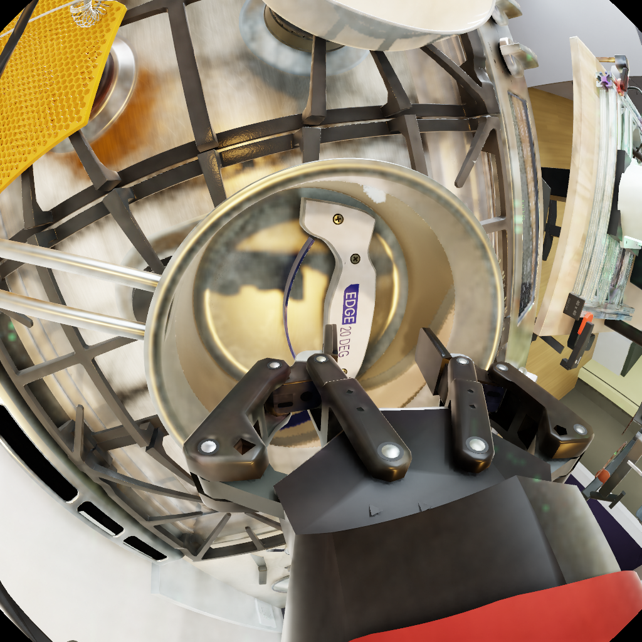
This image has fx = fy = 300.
Looking through the camera, the knife sharpener at (x=348, y=291) is about 19.9 cm away.
The estimated depth of the range knob at (x=510, y=57) from the camera is 17.8 cm.
A straight line from the range knob at (x=510, y=57) to the knife sharpener at (x=348, y=291) would be 31.5 cm long.
